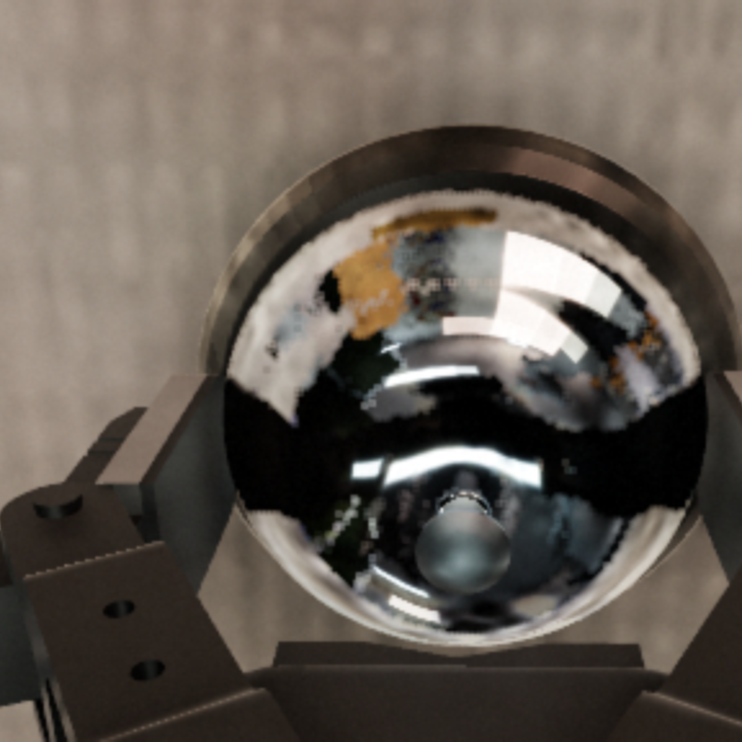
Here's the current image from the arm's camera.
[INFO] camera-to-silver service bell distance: 127 millimetres
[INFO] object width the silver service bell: 74 millimetres
